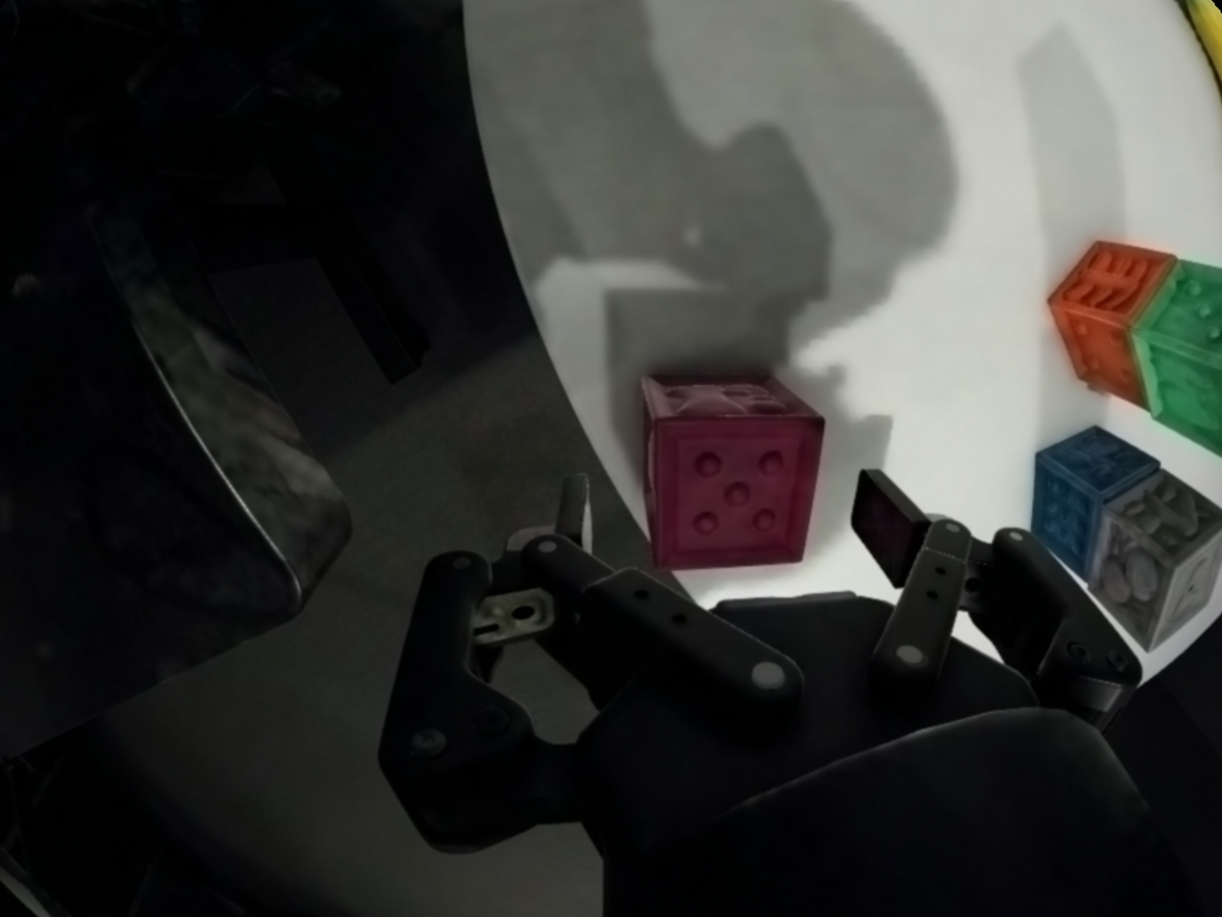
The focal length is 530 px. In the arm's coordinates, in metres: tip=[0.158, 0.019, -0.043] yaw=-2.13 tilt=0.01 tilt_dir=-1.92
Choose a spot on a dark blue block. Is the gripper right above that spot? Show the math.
Dark blue block: at (1068, 497)
Spot straight below the gripper: (699, 433)
Error right in the picture ≈ 0.192 m
Error up in the picture ≈ -0.022 m
Picture right, in the arm's axes = (cos(yaw), sin(yaw)) = (cos(-2.13), sin(-2.13)) = (-0.531, -0.848)
Picture up, in the arm's axes = (-sin(yaw), cos(yaw)) = (0.848, -0.531)
Move = error right × picture right + error up × picture up = 0.192 × (-0.531, -0.848) + (-0.022) × (0.848, -0.531) = (-0.121, -0.151) m
Target = tip + move = (0.158, 0.019) + (-0.121, -0.151) = (0.037, -0.132) m
Distance to move = √((-0.121)² + (-0.151)²) = 0.193 m
Lined up (within 0.02 m)? 0.193 ≥ 0.02, so no
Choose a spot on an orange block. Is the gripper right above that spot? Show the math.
Orange block: at (1111, 365)
Spot straight below the gripper: (699, 433)
Error right in the picture ≈ 0.201 m
Error up in the picture ≈ 0.045 m
Picture right, in the arm's axes = (cos(yaw), sin(yaw)) = (cos(-2.13), sin(-2.13)) = (-0.531, -0.848)
Picture up, in the arm's axes = (-sin(yaw), cos(yaw)) = (0.848, -0.531)
Move = error right × picture right + error up × picture up = 0.201 × (-0.531, -0.848) + 0.045 × (0.848, -0.531) = (-0.069, -0.194) m
Target = tip + move = (0.158, 0.019) + (-0.069, -0.194) = (0.089, -0.175) m
Distance to move = √((-0.069)² + (-0.194)²) = 0.206 m
Lined up (within 0.02 m)? 0.206 ≥ 0.02, so no
